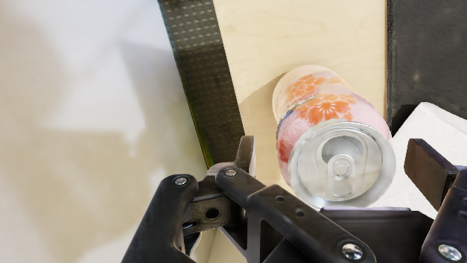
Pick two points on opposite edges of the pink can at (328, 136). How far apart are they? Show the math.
Actual span ≈ 6.0 cm
Edge pixels: (276, 141), (390, 131)
Span in pixels = √((390 - 276)² + (141 - 131)²) = 114 px
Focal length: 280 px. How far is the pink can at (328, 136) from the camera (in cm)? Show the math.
Depth = focal length × actual span / span in pixels = 280 × 6.0 / 114 = 14.7 cm
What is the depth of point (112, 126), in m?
0.59
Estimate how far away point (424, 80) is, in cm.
24.5
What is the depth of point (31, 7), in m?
0.45
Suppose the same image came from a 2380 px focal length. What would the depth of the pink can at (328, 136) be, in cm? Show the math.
Depth = focal length × actual span / span in pixels = 2380 × 6.0 / 114 = 125.3 cm
